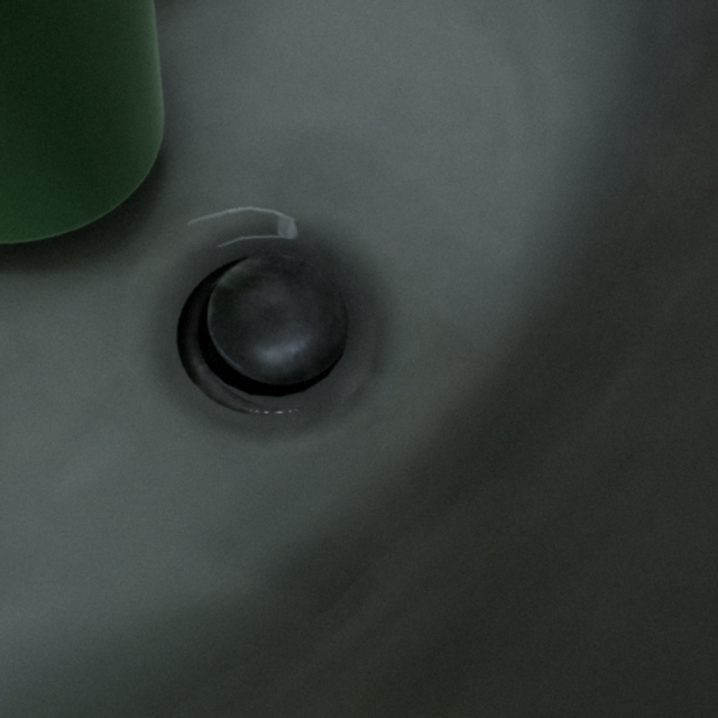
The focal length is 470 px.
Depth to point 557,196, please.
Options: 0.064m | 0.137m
0.137m
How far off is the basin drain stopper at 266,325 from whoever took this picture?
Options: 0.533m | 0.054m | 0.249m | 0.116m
0.116m
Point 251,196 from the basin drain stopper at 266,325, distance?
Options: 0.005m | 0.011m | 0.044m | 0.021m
0.044m
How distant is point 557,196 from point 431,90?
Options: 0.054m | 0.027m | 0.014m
0.054m
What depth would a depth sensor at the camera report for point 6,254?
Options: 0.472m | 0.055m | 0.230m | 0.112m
0.112m
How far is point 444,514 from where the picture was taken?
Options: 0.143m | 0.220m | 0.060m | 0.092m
0.092m
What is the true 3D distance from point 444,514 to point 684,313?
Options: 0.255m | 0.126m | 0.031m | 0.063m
0.063m
